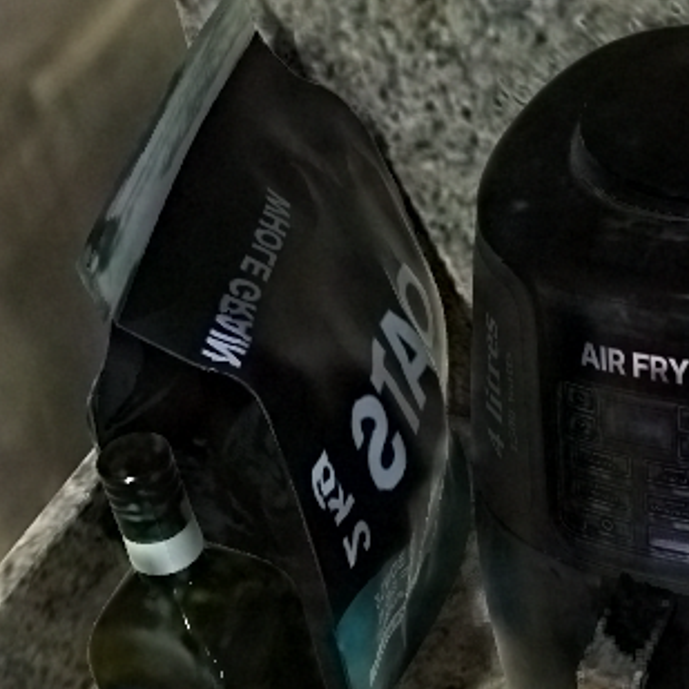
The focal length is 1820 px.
Input: Quick sanity check: the dark glass oil bottle near (x=219, y=687) more than 1m out from the camera? Write 1 for yes and 0 for no.
Output: 0
Input: Of the two, point (x=353, y=139) and point (x=547, y=172), which one is farther back?
Output: point (x=353, y=139)
Input: How far from point (x=353, y=139) is the dark glass oil bottle near (x=219, y=687)? Round it.
Output: roughly 0.41m
Input: Depth of point (x=208, y=636) from the viewer? Round it.
Output: roughly 0.76m
Input: In this picture, how far from the camera is point (x=603, y=168)? Round it.
Output: roughly 0.79m
